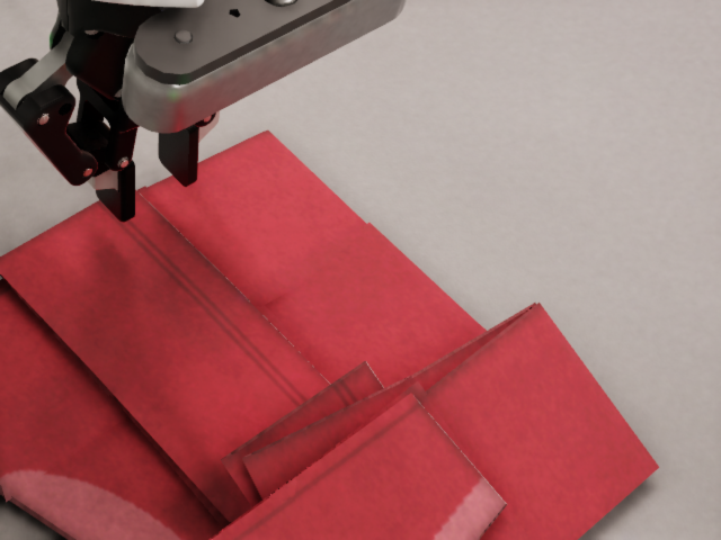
From the viewpoint of this photo, the surface at (x=197, y=44) is 65.6cm away.
From where the picture was taken, the surface at (x=275, y=477) is about 74.4cm away.
Checking the surface at (x=546, y=305) against the surface at (x=310, y=431), the farther from the camera turns out to be the surface at (x=546, y=305).
In camera coordinates, the surface at (x=276, y=136) has a depth of 92.5cm.
The camera's distance to the surface at (x=468, y=287) comes out to 87.4cm.
